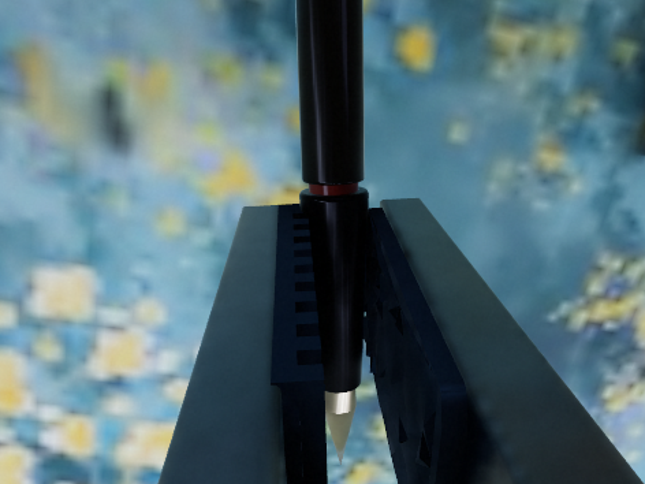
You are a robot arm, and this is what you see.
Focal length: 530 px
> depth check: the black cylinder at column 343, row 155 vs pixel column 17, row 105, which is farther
pixel column 17, row 105
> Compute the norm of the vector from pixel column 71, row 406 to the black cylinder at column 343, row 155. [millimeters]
around 121 mm
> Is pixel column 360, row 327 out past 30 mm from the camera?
yes
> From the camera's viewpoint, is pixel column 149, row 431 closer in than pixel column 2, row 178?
no
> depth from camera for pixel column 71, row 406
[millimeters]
around 145 mm
